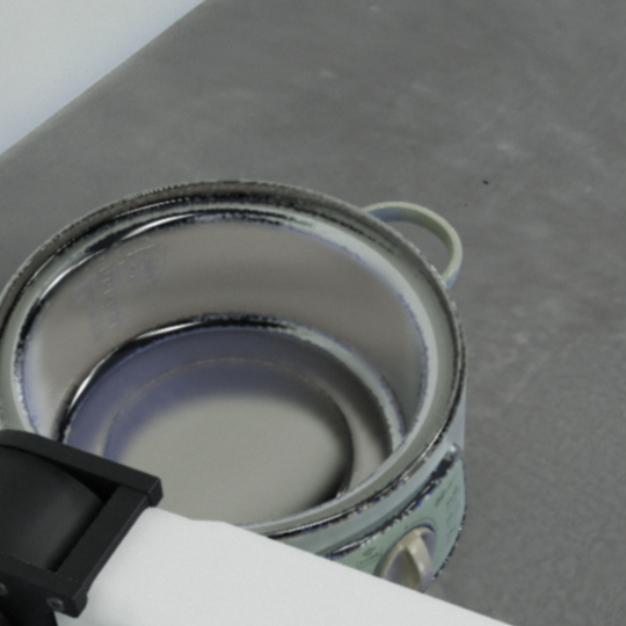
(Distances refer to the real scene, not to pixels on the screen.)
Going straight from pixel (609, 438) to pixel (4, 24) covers 46.6 centimeters.
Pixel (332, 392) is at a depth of 85.6 centimeters.
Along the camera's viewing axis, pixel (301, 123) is 108.3 centimeters out.
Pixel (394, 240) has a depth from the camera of 81.6 centimeters.
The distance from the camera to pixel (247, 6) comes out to 117.3 centimeters.
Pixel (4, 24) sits 100.8 centimeters from the camera.
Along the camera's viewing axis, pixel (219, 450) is 82.4 centimeters out.
